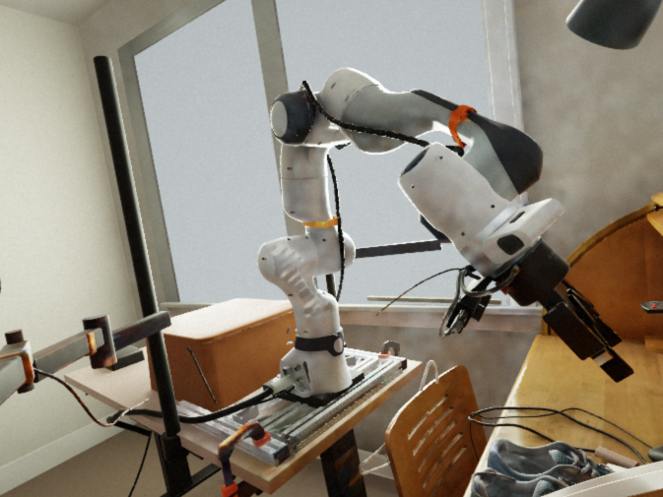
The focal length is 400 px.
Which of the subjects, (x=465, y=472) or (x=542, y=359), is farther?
(x=542, y=359)

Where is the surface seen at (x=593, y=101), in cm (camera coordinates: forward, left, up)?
(118.7, -77.0, 43.0)

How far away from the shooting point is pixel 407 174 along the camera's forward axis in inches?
20.12

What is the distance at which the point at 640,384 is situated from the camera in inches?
35.37

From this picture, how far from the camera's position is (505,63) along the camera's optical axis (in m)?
1.284

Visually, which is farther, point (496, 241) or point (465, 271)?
point (465, 271)

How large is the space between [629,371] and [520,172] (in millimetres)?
266

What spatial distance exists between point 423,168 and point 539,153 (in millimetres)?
174

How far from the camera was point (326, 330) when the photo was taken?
3.180ft

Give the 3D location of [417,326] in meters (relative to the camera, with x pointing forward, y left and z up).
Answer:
(1.598, -0.343, -0.311)

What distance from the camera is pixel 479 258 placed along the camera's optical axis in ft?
1.583

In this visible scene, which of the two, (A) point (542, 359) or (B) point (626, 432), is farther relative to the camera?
(A) point (542, 359)

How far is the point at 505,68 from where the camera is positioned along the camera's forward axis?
1.286 meters

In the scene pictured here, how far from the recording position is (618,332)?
1.166 m

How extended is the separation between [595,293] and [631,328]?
0.434 ft

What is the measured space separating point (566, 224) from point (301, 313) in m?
0.899

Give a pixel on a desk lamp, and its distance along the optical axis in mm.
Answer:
[618, 8], 525 mm

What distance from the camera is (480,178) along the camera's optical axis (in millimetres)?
489
